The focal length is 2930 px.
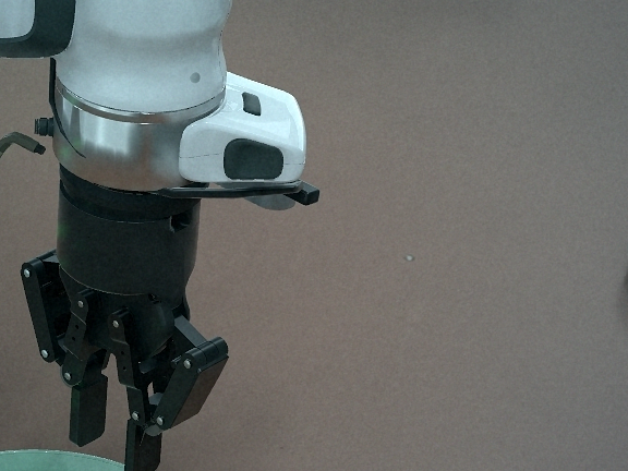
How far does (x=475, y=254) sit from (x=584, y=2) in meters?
0.440

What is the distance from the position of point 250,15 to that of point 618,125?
322 mm

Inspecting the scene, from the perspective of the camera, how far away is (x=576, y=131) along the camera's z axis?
2.227 meters

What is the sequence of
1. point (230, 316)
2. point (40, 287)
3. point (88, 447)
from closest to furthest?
point (40, 287), point (88, 447), point (230, 316)

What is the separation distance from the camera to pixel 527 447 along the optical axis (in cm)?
184.9

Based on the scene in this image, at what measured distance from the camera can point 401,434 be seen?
185.1 centimetres

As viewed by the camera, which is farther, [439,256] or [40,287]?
[439,256]

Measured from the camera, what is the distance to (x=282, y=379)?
1.896m

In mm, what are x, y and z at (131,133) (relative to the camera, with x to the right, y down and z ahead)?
(-92, -52, 1479)

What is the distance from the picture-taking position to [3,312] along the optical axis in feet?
6.371

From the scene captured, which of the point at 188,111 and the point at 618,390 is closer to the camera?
the point at 188,111

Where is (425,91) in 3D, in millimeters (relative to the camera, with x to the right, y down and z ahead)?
(86, -112, 2267)

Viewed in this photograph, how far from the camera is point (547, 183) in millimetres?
2152

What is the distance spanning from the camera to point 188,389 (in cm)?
154.9

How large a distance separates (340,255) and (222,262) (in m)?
0.084

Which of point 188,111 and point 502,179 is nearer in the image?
point 188,111

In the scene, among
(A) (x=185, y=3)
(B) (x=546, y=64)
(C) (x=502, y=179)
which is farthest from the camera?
(B) (x=546, y=64)

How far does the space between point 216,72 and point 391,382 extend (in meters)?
0.459

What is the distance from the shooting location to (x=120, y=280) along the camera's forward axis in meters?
1.528

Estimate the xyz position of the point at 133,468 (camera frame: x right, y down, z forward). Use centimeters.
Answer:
(-9.9, 12.8, 160.5)

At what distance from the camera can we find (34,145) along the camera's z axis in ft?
5.161

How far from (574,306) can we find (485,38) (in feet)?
1.346

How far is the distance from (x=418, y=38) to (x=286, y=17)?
0.108m
